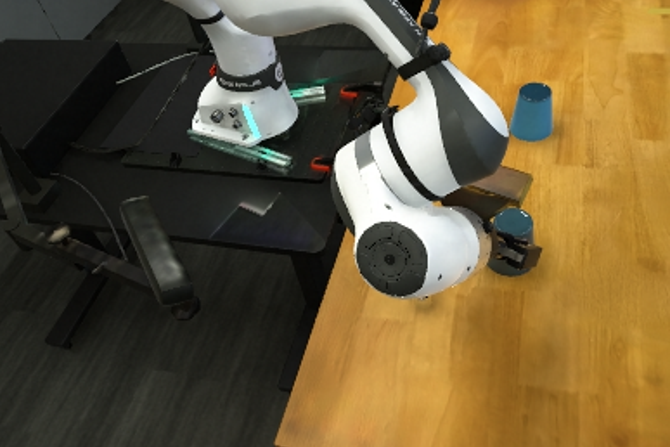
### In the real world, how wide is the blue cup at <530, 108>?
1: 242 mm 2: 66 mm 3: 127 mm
2

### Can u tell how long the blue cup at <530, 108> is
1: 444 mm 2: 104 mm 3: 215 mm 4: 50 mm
2

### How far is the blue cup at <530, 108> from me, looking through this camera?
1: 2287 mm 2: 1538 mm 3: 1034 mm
3

